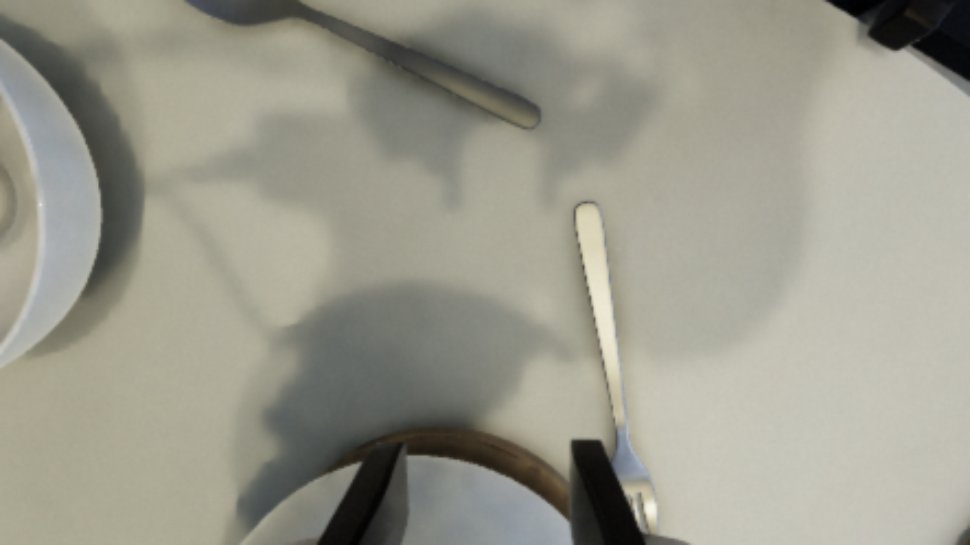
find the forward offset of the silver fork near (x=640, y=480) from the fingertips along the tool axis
4.3 in
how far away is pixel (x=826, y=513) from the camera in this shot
8.8 in
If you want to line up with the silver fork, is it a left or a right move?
Right
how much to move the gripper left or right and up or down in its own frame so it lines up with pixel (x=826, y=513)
6.9 in to the right and 4.1 in down
